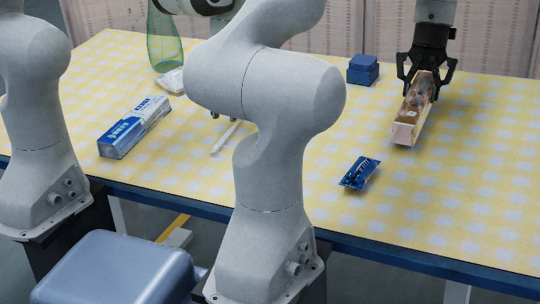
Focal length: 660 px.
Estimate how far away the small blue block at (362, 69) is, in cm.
172.5
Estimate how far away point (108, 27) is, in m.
2.16
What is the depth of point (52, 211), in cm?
128.5
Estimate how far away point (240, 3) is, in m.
1.38
